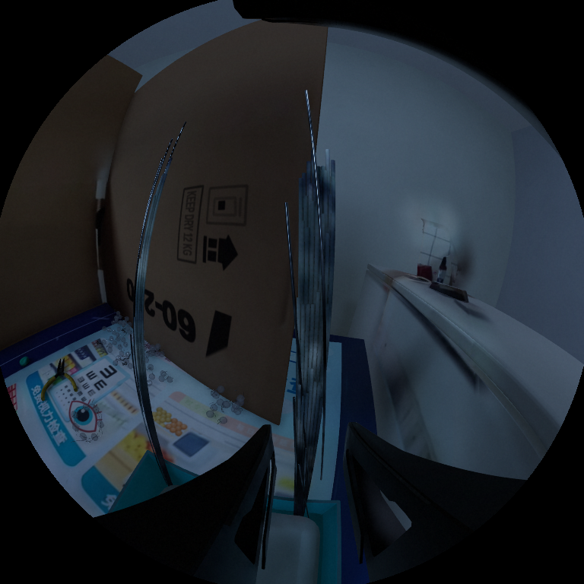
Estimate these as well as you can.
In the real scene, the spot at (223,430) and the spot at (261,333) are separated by 0.169 meters, point to point.
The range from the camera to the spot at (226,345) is 0.281 meters.
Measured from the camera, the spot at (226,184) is 0.225 meters away.
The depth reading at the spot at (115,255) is 0.406 meters.
